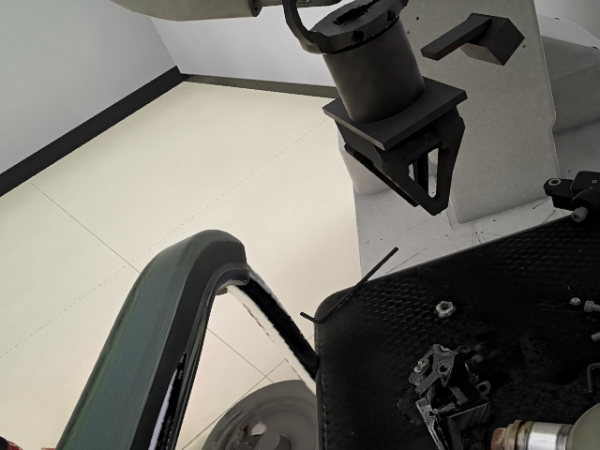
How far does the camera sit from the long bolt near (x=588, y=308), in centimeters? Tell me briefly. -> Depth: 42.5 centimeters.
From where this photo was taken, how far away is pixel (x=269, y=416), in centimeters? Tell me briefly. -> Looks like 104.9 centimeters.
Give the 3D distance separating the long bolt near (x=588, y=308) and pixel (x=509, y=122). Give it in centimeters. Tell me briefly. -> Straight line: 45.9 centimeters.
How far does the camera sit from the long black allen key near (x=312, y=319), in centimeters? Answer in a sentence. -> Its depth is about 54.1 centimeters.
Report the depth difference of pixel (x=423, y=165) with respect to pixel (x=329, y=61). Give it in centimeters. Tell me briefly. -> 8.0 centimeters more distance.
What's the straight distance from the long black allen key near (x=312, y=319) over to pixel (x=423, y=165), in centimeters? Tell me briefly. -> Roughly 17.9 centimeters.
